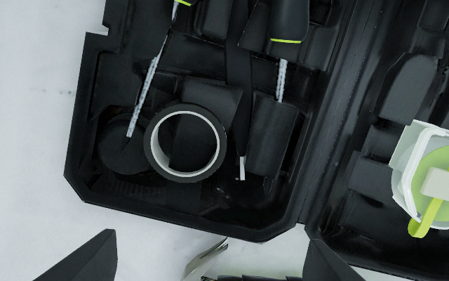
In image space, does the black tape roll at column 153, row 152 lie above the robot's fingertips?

Yes.

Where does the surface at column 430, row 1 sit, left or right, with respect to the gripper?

It's right for the surface at column 430, row 1.

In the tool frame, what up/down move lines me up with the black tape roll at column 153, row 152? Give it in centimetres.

The TCP, moving up or down in the end effector's frame to center on the black tape roll at column 153, row 152, needs to go 3.4 cm down.

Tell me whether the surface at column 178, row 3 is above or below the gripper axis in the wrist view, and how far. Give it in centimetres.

Roughly 5.0 cm up.

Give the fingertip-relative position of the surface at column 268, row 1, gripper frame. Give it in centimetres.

Move the gripper 2.6 cm right, 5.1 cm up and 14.1 cm forward.

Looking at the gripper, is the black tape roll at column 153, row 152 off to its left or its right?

Left.

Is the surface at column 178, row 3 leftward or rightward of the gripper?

I'd say left.

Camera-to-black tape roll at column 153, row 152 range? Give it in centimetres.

Roughly 23.1 cm from the viewpoint.

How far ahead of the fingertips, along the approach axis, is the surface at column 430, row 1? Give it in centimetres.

15.8 cm along the approach axis.

